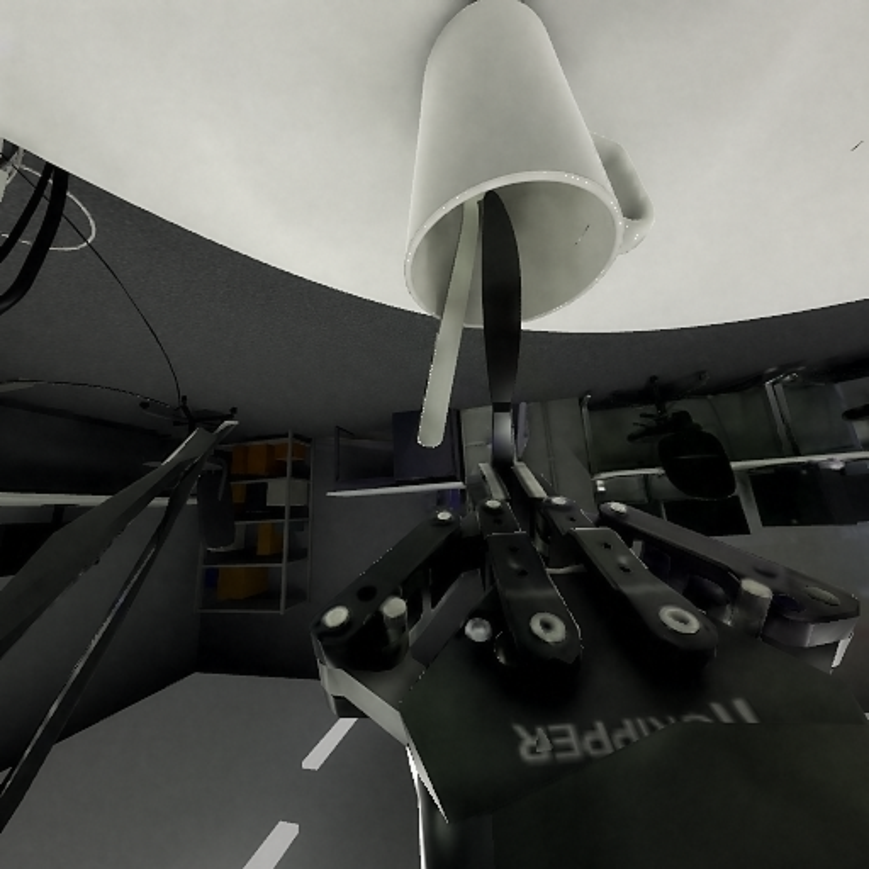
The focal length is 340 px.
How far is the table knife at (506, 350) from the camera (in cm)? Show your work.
Real span ≈ 1.5 cm
Opposite edges: (485, 350), (518, 350)
Span in pixels = 518 − 485 = 33 px
Distance = focal length × real span ÷ span in pixels = 340 × 1.5 ÷ 33 = 15.5 cm
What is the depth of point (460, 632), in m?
0.076
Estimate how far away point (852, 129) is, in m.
0.201
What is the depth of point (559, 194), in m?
0.166
